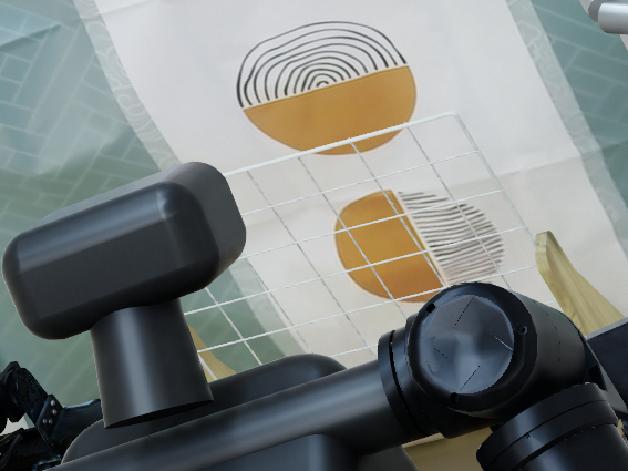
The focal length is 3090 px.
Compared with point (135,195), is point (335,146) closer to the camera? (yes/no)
No.
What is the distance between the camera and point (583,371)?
Approximately 2.08 m.
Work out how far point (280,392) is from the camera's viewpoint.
Approximately 2.09 m.
